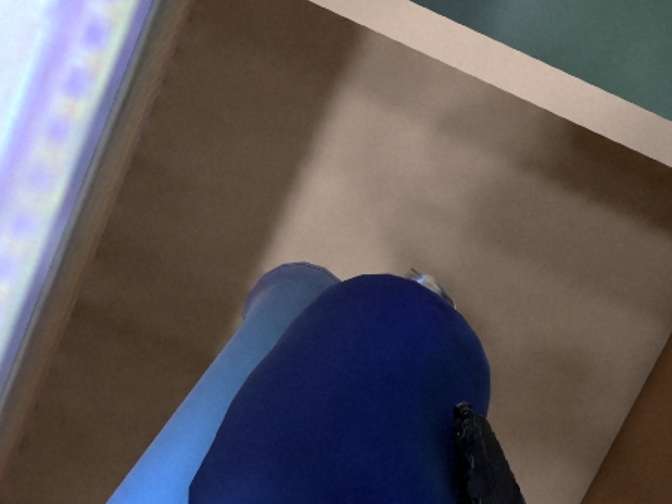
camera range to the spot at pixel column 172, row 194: 329 mm.
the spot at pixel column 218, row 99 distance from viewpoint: 316 mm.
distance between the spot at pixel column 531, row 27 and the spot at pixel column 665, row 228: 580 mm.
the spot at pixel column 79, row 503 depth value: 372 mm.
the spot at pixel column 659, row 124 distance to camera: 173 mm.
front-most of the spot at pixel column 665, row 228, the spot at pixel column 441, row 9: The spot at pixel column 665, row 228.
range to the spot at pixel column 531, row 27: 818 mm.
